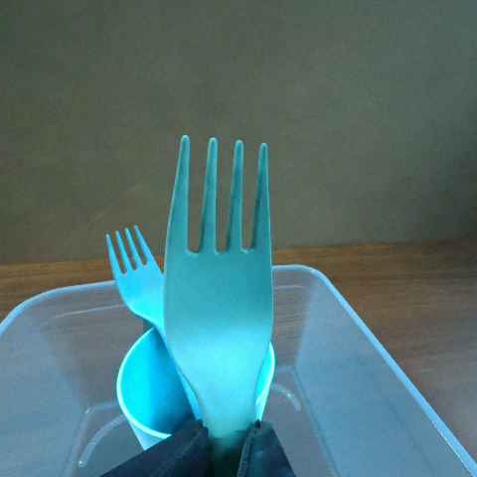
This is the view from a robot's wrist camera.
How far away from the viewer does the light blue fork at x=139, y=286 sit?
6.2 in
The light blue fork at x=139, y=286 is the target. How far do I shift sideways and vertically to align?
left: 2.7 in; up: 0.9 in
